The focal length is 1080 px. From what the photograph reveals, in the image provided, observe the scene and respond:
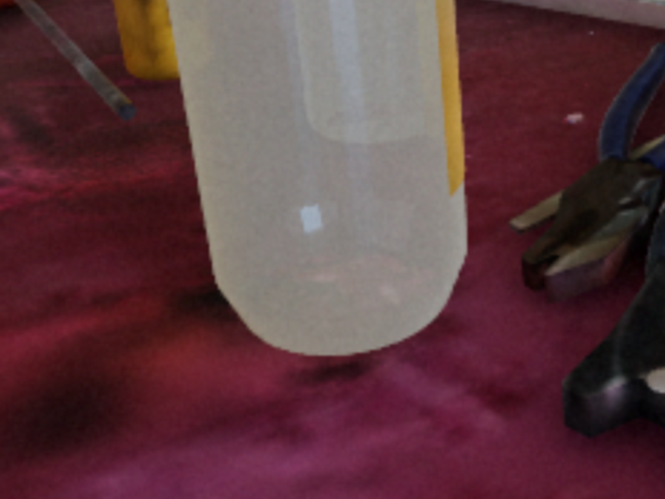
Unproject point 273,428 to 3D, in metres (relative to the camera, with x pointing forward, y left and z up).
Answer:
(0.288, 0.013, -0.045)

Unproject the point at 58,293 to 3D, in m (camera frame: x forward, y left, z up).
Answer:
(0.365, 0.083, -0.013)

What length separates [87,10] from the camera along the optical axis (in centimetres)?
67.2

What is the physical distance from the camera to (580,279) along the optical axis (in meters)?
0.317

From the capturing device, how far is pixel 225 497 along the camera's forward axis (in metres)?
0.268

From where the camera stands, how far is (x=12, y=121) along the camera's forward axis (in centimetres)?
51.0

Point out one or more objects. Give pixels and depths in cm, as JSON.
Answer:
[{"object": "blue handled pliers", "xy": [577, 236], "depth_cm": 32.9}]

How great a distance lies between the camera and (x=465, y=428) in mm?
276

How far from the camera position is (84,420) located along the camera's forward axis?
303 mm

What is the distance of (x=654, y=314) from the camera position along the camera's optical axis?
28.2 centimetres

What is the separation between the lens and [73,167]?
1.494 feet
